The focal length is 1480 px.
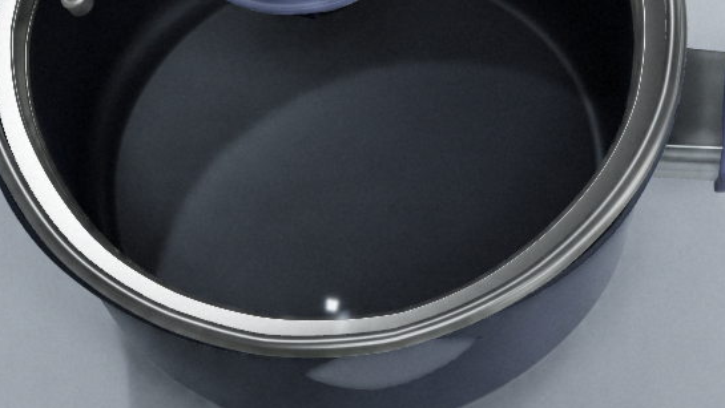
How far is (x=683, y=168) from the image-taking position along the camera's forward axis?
1.133 feet

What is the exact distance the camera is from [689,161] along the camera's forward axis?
1.123 ft

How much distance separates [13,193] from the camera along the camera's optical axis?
331 mm

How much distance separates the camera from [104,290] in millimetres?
318

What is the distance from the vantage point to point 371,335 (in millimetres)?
307

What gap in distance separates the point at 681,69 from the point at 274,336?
0.108 m

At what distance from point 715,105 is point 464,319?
84 mm

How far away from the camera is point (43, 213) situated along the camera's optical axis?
12.89 inches

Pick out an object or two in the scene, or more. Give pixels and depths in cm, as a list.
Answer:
- cookware (378,149): 31.6 cm

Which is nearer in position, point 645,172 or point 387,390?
point 645,172

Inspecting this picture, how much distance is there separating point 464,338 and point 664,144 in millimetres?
65

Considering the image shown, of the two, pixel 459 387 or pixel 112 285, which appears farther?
pixel 459 387

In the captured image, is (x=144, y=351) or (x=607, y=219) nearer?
(x=607, y=219)

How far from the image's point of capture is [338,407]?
0.366 meters

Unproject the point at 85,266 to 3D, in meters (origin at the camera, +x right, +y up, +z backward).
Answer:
(-0.059, -0.013, -0.321)

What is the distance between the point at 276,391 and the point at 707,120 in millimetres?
120

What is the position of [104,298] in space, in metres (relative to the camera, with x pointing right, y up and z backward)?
(-0.056, -0.020, -0.324)

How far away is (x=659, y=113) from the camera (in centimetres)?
32.3
